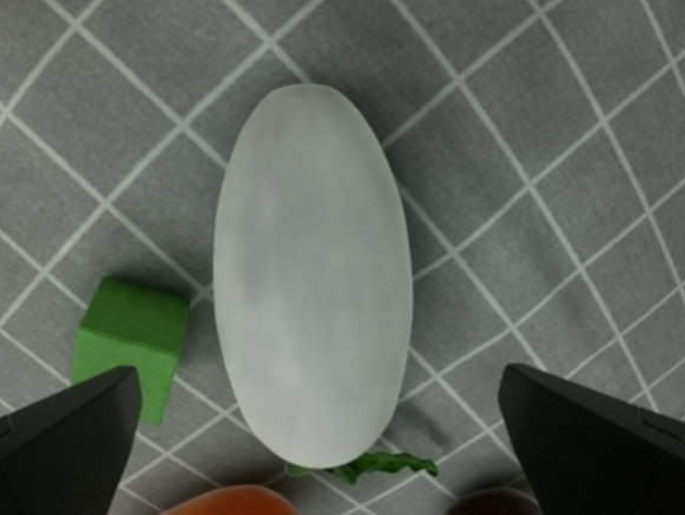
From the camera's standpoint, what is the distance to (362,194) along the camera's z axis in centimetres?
13.2

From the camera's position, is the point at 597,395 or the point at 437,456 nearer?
the point at 597,395

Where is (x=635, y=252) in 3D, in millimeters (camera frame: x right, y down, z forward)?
(123, -3, 209)

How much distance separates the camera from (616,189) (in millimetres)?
194

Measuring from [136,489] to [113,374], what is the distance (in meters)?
0.175

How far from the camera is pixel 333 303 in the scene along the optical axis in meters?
0.135

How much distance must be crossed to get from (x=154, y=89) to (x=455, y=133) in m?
0.097

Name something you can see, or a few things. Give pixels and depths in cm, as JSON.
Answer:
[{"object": "white radish", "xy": [319, 170], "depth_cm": 12.7}]

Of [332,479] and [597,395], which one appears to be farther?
[332,479]

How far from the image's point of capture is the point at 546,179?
0.188m

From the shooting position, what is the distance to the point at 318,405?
0.486ft

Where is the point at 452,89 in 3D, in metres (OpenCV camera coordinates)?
(0.035, -0.053, 0.169)

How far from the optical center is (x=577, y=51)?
0.167 m

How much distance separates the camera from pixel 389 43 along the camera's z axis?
0.160 metres

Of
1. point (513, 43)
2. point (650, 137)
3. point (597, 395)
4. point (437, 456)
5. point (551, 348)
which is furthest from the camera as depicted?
point (437, 456)

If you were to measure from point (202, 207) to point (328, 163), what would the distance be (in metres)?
0.069

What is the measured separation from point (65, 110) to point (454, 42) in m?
0.126

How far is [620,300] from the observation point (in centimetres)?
21.9
